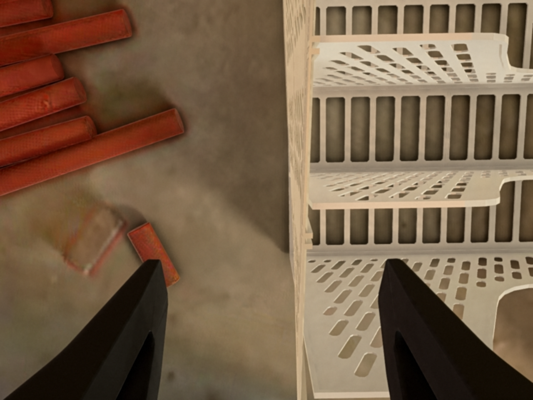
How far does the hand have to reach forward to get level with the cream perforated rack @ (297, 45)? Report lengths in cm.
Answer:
Approx. 20.2 cm.
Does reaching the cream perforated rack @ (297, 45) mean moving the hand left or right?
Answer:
Confirmed: right.
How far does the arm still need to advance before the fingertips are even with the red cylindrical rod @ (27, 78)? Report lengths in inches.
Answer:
13.3 in or so.
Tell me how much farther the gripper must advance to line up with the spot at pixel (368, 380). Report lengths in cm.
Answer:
It's 5.6 cm.
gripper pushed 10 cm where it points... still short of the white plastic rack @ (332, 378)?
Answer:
No
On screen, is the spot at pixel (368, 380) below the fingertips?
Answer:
Yes.
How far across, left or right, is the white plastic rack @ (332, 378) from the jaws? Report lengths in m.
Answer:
My estimate is 0.032 m right.
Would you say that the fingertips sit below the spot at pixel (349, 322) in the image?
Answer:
No.
